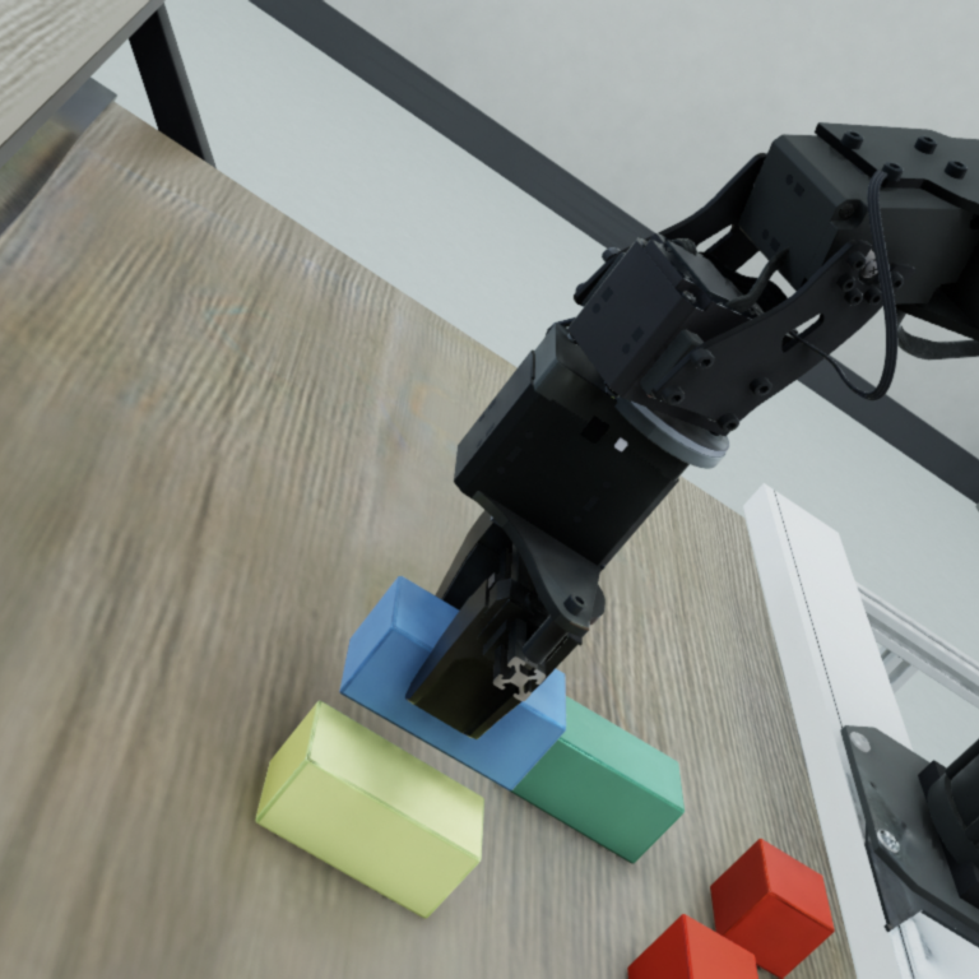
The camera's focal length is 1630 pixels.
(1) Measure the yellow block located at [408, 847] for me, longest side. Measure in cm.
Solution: 6.7 cm
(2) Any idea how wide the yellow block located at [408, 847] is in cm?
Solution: 4.0 cm
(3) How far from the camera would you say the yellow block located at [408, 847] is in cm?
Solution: 46.8 cm
